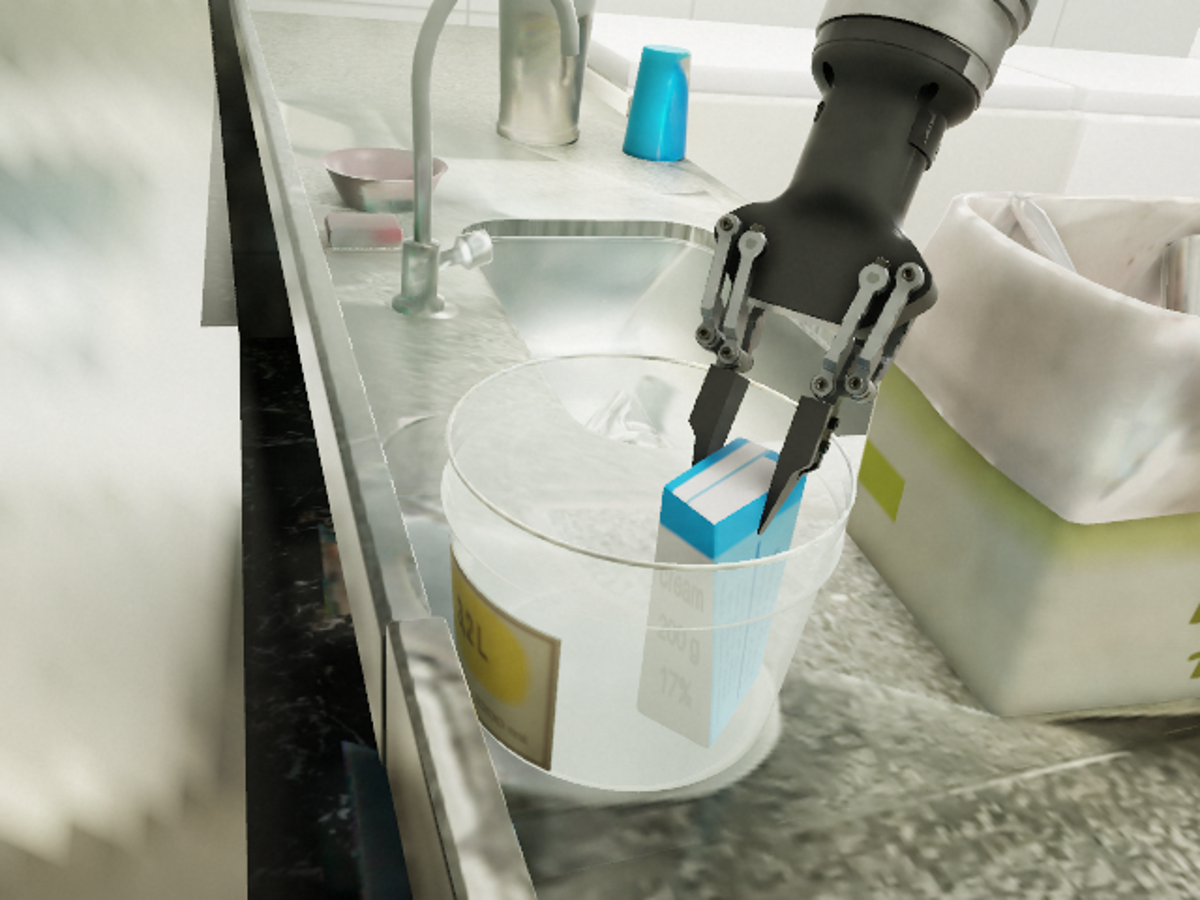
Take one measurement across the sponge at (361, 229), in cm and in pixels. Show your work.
Actual span ≈ 7.3 cm
Edge pixels: (326, 229), (400, 229)
Span in the image = 400 - 326 = 74 px
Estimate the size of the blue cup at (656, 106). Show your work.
Actual span ≈ 15.7 cm
Edge pixels: (653, 160), (661, 45)
Span in the image = √((661 - 653)² + (160 - 45)²) = 115 px
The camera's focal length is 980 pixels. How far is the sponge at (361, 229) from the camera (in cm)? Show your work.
Depth = focal length · actual span / span in the image = 980 · 7.3 / 74 = 96.7 cm
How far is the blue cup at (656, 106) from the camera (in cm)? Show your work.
Depth = focal length · actual span / span in the image = 980 · 15.7 / 115 = 133.8 cm
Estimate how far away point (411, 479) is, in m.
0.636
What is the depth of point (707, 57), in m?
1.992
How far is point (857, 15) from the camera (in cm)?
37.4
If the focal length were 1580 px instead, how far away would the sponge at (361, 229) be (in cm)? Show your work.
Depth = focal length · actual span / span in the image = 1580 · 7.3 / 74 = 155.9 cm
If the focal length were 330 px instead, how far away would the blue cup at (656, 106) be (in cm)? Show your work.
Depth = focal length · actual span / span in the image = 330 · 15.7 / 115 = 45.1 cm
